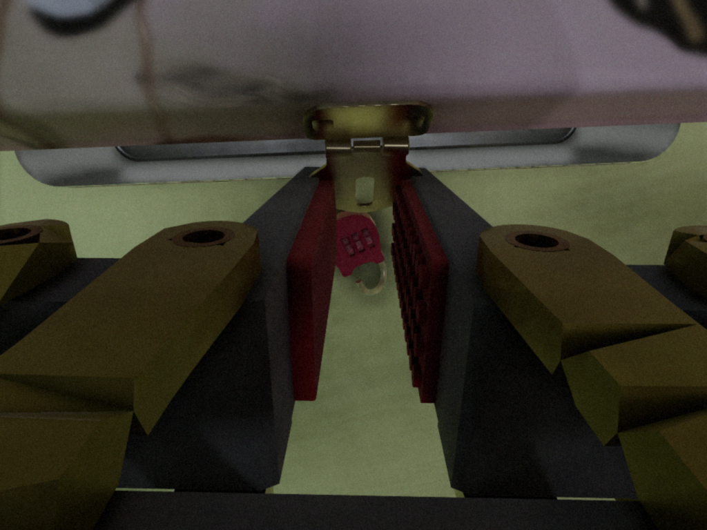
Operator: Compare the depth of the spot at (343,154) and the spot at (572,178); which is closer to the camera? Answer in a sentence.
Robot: Looking at the spot at (343,154) and the spot at (572,178), the camera sits closer to the spot at (343,154).
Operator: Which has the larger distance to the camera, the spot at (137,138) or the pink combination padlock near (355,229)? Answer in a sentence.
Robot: Checking the spot at (137,138) against the pink combination padlock near (355,229), the farther from the camera turns out to be the pink combination padlock near (355,229).
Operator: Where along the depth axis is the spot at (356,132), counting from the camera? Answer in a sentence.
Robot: The photo places the spot at (356,132) at a depth of 82 mm.
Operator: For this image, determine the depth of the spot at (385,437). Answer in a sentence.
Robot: The spot at (385,437) has a depth from the camera of 298 mm.
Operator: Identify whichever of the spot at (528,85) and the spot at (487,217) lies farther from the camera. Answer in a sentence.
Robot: In this photo, of the spot at (528,85) and the spot at (487,217), the more distant one is the spot at (487,217).
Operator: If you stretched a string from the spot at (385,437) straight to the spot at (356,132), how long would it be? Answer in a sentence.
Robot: From the spot at (385,437) to the spot at (356,132) it is 258 mm.
